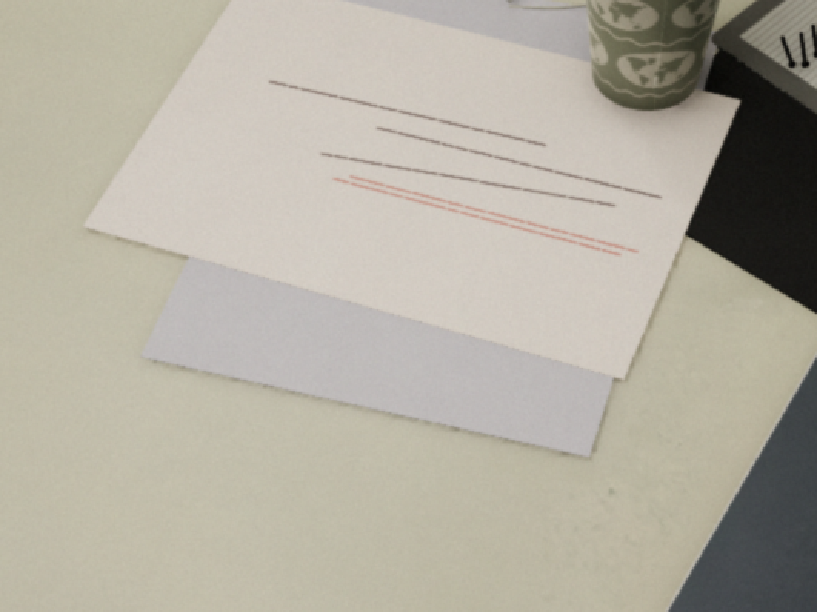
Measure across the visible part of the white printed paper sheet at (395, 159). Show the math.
Physical size ≈ 27.7 cm
Edges: (169, 95), (681, 240)
Apparent size = √((681 - 169)² + (240 - 95)²) = 532 px
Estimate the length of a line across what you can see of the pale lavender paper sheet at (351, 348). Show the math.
Physical size ≈ 21.5 cm
Edges: (164, 307), (604, 405)
Apparent size = √((604 - 164)² + (405 - 307)²) = 451 px
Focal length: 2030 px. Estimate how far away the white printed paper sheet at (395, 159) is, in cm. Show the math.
Distance from the camera = focal length · physical size / apparent size = 2030 · 27.7 / 532 = 105.7 cm
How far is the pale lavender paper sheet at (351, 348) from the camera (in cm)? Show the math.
Distance from the camera = focal length · physical size / apparent size = 2030 · 21.5 / 451 = 96.8 cm
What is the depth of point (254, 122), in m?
1.038
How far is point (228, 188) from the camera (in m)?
1.011
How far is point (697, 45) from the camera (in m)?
1.012
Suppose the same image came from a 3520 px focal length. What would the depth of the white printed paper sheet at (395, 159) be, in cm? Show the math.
Distance from the camera = focal length · physical size / apparent size = 3520 · 27.7 / 532 = 183.3 cm
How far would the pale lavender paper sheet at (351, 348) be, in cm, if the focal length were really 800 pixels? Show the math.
Distance from the camera = focal length · physical size / apparent size = 800 · 21.5 / 451 = 38.1 cm
